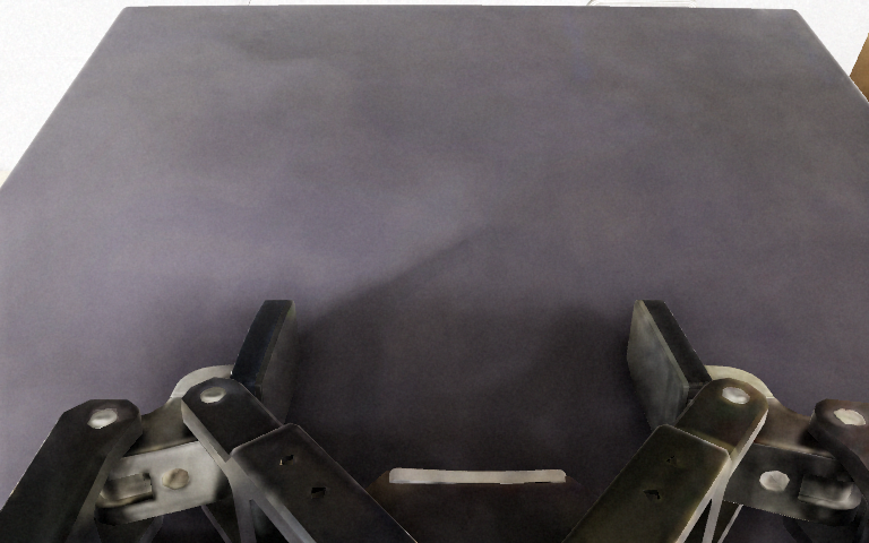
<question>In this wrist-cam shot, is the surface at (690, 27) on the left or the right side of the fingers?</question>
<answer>right</answer>
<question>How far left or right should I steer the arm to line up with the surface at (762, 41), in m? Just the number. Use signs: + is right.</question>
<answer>+0.13</answer>
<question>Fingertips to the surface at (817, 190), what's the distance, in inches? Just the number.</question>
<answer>5</answer>
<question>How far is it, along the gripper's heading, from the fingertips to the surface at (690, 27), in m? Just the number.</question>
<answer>0.16</answer>
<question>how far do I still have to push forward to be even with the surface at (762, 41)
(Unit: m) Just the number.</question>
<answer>0.14</answer>
